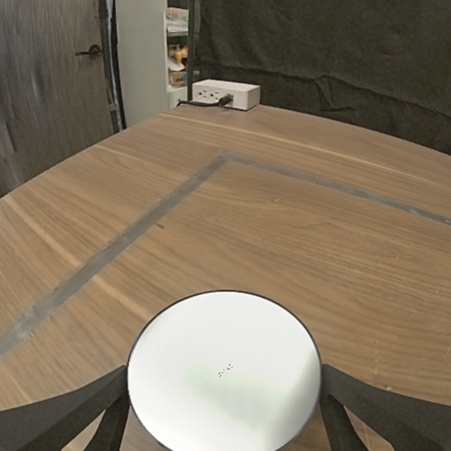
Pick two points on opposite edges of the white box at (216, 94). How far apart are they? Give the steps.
Real span ≈ 15.3 cm
Endpoints: (192, 92), (260, 98)
Span in the image = √((260 − 192)² + (98 − 92)²) = 68 px
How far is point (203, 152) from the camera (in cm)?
38.8
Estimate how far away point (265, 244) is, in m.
0.237
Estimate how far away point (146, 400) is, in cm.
8.0
